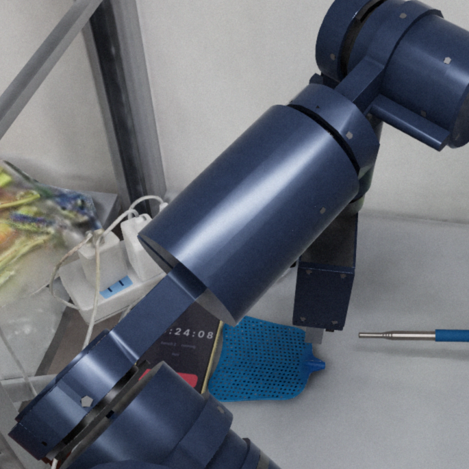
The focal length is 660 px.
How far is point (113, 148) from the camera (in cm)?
78.6
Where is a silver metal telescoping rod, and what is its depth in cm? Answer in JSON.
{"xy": [406, 335], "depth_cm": 66.4}
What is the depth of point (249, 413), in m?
0.65
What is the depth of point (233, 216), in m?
0.33
